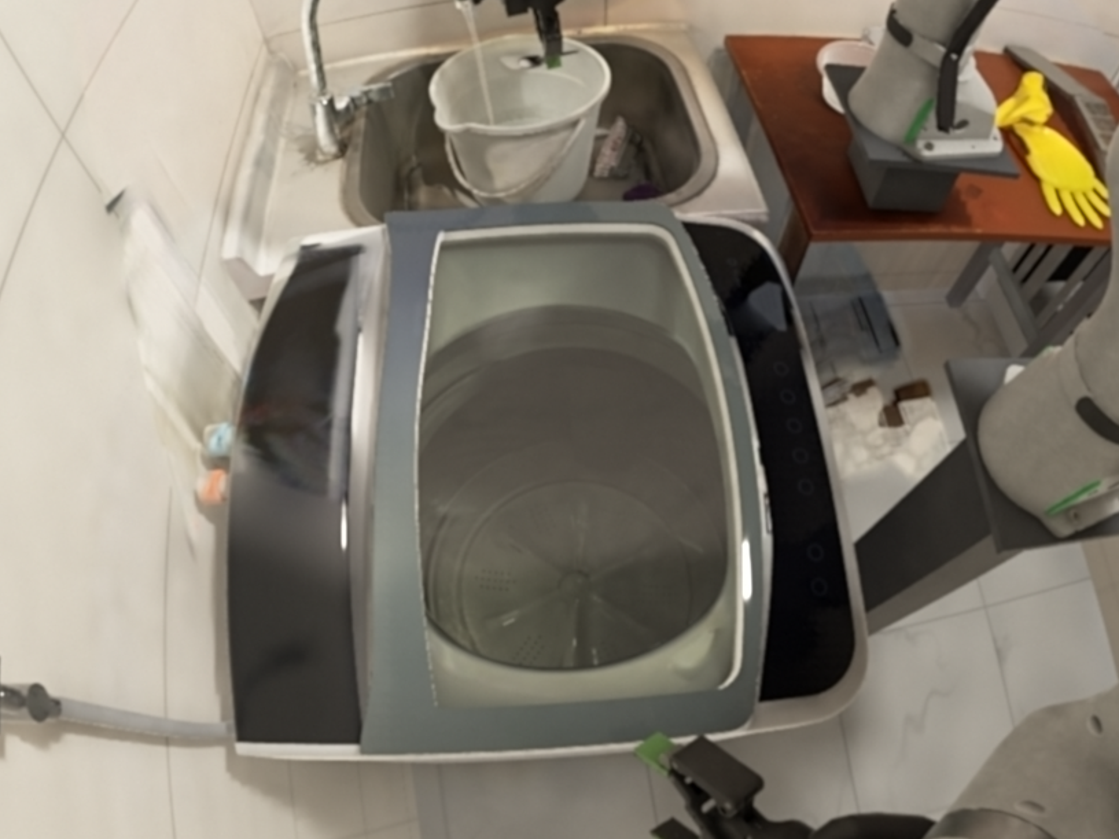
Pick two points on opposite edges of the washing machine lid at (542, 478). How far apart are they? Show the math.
True span ~ 36.3 cm
Endpoints: (373, 478), (757, 478)
Span in pixels = 757 - 373 = 384 px
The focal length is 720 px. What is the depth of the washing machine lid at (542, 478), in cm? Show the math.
Distance = focal length * true span / span in pixels = 720 * 36.3 / 384 = 68.1 cm
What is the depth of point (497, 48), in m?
1.051
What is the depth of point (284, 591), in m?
0.603
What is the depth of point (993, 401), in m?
0.647
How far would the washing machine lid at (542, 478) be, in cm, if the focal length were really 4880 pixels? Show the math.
Distance = focal length * true span / span in pixels = 4880 * 36.3 / 384 = 461.3 cm
